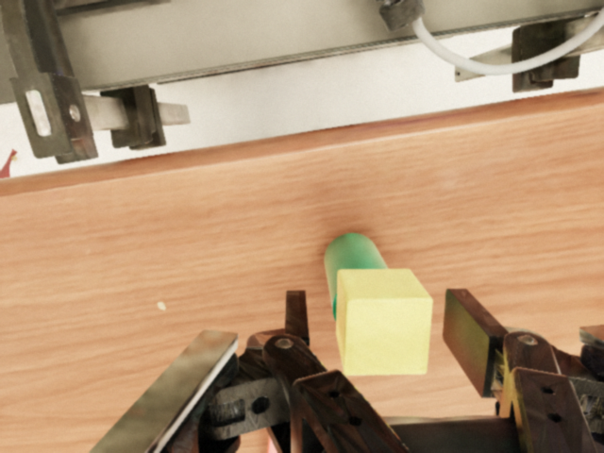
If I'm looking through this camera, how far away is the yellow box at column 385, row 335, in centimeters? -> about 15cm
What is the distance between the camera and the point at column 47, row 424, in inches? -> about 10in
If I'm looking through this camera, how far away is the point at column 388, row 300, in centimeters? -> about 14cm
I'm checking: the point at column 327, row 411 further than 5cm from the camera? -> yes
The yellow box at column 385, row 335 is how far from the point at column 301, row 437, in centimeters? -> about 6cm
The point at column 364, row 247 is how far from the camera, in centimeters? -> about 21cm
